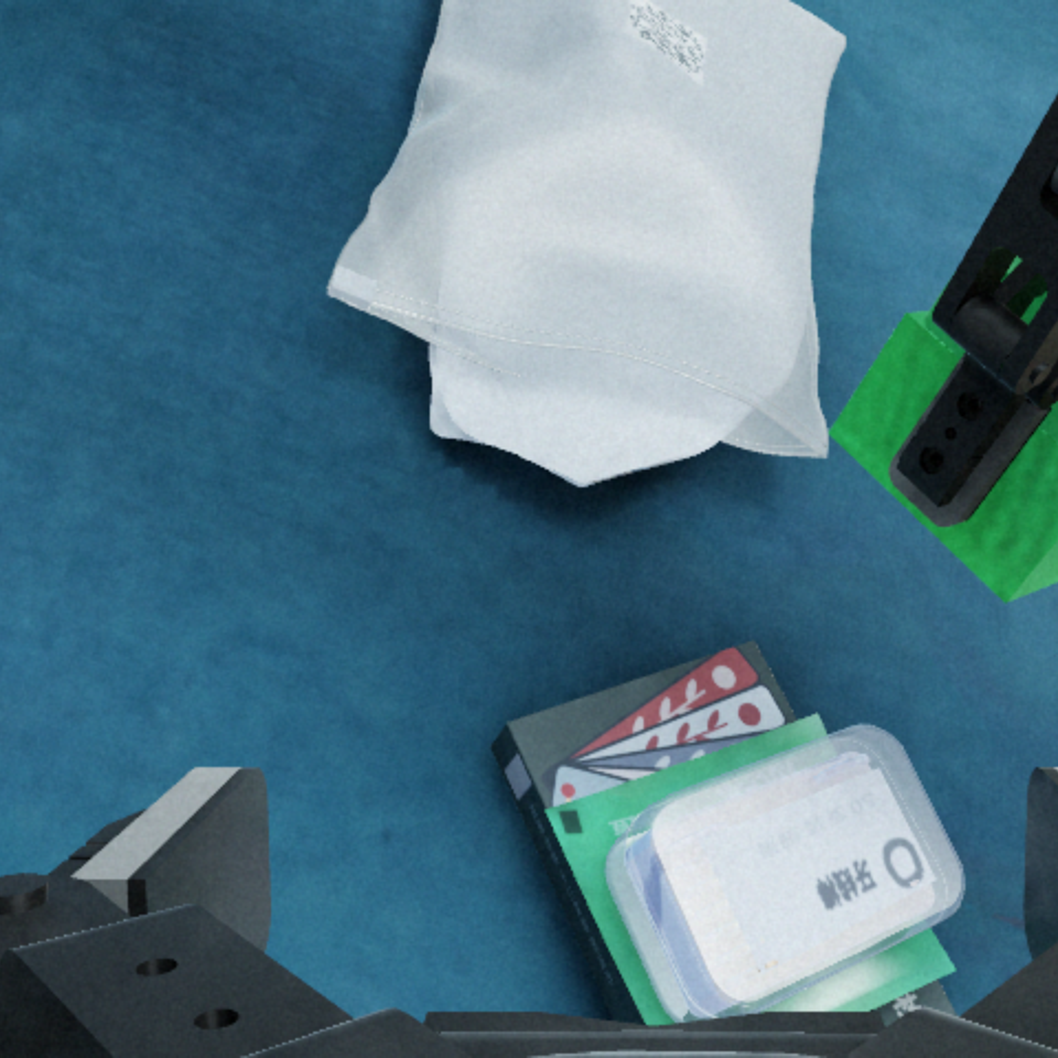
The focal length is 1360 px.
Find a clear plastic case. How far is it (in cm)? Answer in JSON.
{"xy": [717, 851], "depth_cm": 35.6}
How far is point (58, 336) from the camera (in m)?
0.435
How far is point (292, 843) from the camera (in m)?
0.379
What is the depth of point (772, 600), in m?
0.485
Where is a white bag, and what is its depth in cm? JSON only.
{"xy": [545, 210], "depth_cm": 47.3}
